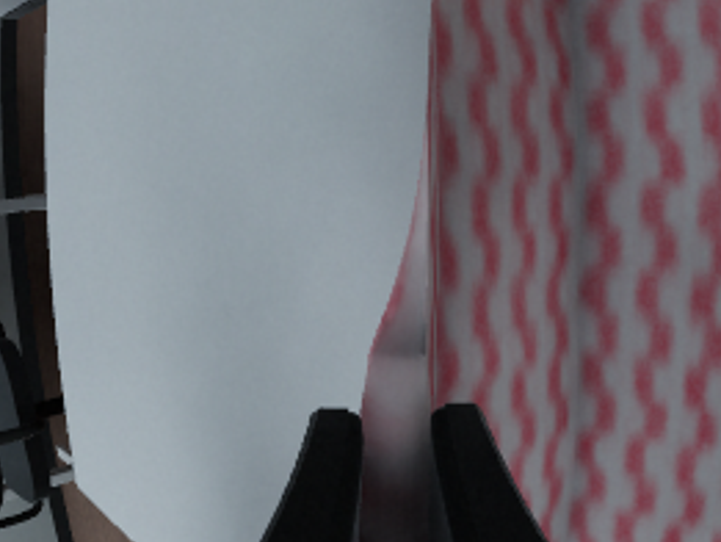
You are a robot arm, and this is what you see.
> In this picture, how far from the camera is the pink striped towel at x=620, y=432, in centimeters? Reply in plain English.
17.8 centimetres or so.
> What's the range from the camera to the spot at pixel x=122, y=358, in centimeters? Reply in plain English.
Roughly 42.5 centimetres from the viewpoint.
> What's the 3D distance the pink striped towel at x=620, y=432 to the spot at pixel x=700, y=319, in centimeters? Reply in plain English.
Around 4.1 centimetres.
> Tell which is farther away: the spot at pixel x=700, y=319 or the spot at pixel x=346, y=230. Reply in plain English.
The more distant is the spot at pixel x=346, y=230.
> What distance is the spot at pixel x=559, y=62 from the camera at, in centimeters? Reply in plain English.
16.7 centimetres, roughly.
> What distance separates the spot at pixel x=117, y=360 from the camera, in centimeters? Reply in plain English.
Roughly 43.2 centimetres from the viewpoint.
> How far back from the lens is the spot at pixel x=233, y=17, in centimeters? Reply in plain English.
Somewhere near 29.6 centimetres.
> The spot at pixel x=117, y=360 is how far from the spot at pixel x=233, y=17, in centimeters? Reply in plain English.
Roughly 24.6 centimetres in a straight line.
